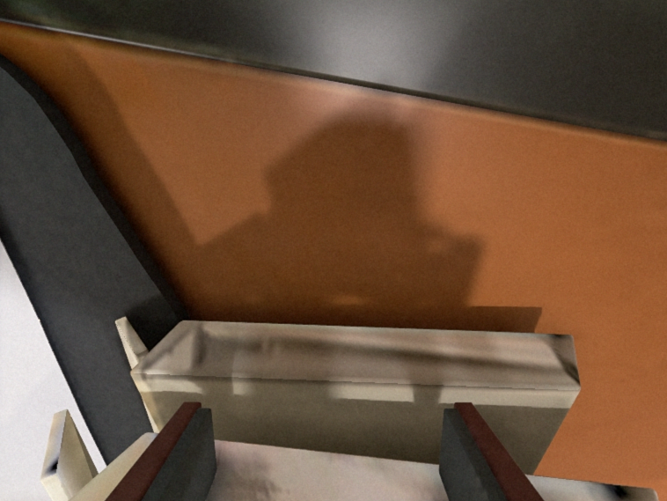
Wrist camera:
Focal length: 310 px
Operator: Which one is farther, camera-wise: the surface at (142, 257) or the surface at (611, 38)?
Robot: The surface at (142, 257).
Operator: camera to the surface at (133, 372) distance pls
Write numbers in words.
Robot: Ten centimetres.
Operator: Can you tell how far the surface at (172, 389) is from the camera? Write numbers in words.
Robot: Ten centimetres.
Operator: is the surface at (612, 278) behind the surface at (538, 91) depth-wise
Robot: Yes.
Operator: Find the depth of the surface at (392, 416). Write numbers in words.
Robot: Ten centimetres.
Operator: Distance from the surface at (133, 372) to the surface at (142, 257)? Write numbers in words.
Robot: Four centimetres.
